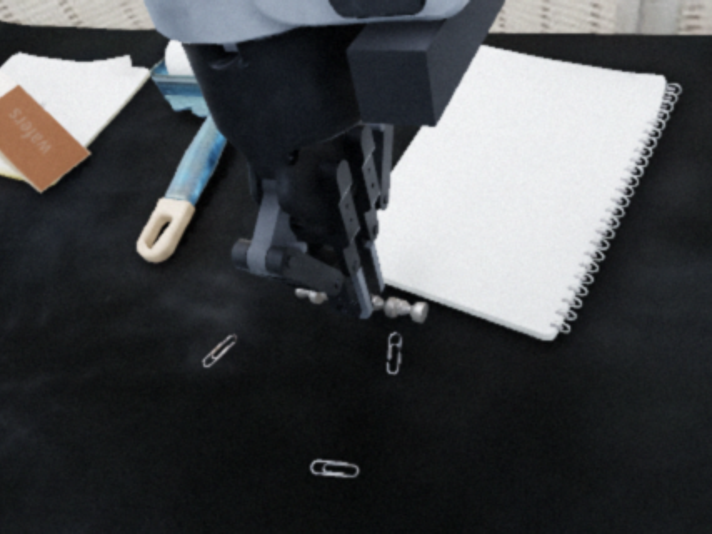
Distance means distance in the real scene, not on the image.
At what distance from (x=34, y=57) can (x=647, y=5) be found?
0.62 m

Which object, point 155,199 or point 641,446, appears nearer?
point 641,446

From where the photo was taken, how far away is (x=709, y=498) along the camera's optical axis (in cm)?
28.0

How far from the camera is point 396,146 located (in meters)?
0.46

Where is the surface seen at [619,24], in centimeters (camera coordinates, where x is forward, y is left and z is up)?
(62.2, -26.1, 24.0)

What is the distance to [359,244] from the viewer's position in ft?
1.08

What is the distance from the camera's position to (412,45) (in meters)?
0.18

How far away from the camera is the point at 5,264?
497mm

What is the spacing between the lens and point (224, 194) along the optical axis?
479 mm

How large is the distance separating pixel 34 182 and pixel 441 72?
0.45 metres

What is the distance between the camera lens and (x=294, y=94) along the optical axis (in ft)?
0.73

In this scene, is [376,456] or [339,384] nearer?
[376,456]

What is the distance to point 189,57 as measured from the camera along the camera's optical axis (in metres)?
0.23

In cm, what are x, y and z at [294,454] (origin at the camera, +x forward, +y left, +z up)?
(34.2, 3.4, -10.2)

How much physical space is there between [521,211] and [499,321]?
77 millimetres

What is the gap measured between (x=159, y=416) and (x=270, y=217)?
0.607ft

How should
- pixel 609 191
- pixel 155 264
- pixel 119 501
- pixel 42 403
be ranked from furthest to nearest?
pixel 155 264 > pixel 42 403 > pixel 609 191 > pixel 119 501
